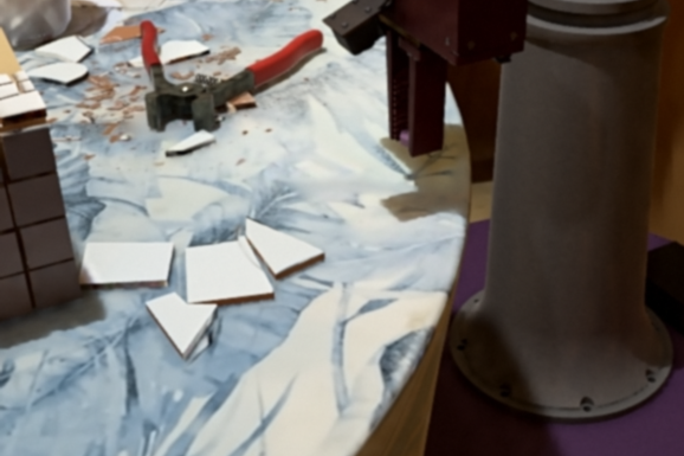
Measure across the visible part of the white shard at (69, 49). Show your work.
Physical size: about 4.6 cm
Opposite edges: (36, 49), (94, 49)
Size in the image = 94 - 36 = 58 px
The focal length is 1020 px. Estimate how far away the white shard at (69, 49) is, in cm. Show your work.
Depth = focal length * physical size / size in the image = 1020 * 4.6 / 58 = 80.9 cm
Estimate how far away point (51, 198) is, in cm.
50.7
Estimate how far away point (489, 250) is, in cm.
109.7
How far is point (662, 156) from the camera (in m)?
1.54
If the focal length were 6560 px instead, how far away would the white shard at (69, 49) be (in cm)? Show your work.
Depth = focal length * physical size / size in the image = 6560 * 4.6 / 58 = 520.3 cm
